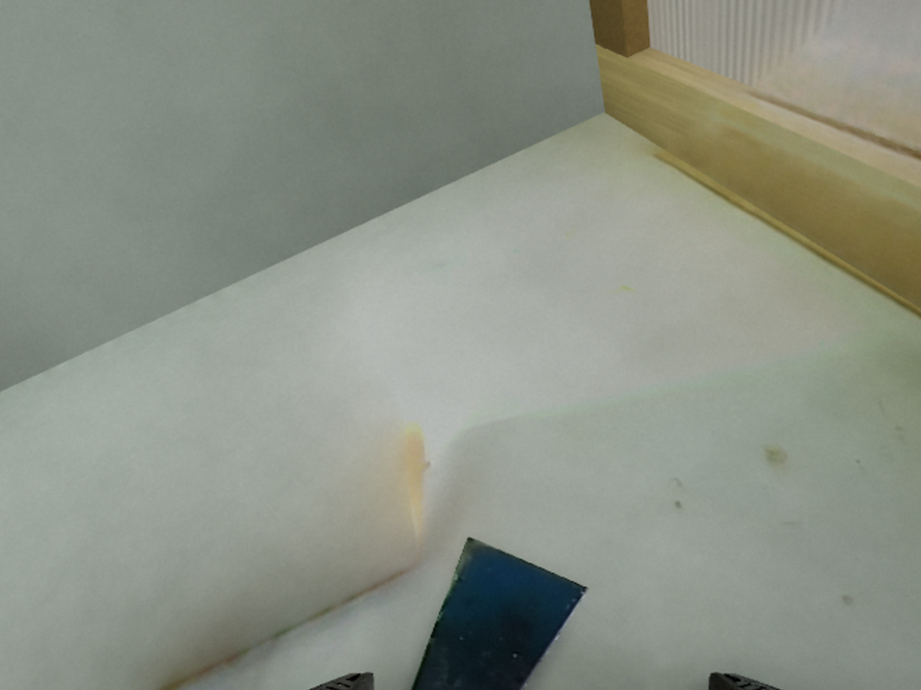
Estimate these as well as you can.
Question: How far would my fingertips travel in a straight line to get to the spot at pixel (x=25, y=74) (centimeters)? Number only.
Answer: 43.6

Question: which direction should the robot hand go, and how much, to face the spot at pixel (x=904, y=549) straight on
Answer in centimeters. Number only. Count right and down as positive.
Answer: [+12.7, -2.5]

Question: Quick check: fingertips to the spot at pixel (x=904, y=549), along the approach axis, how far (centimeters)? Number only.
Answer: 1.9

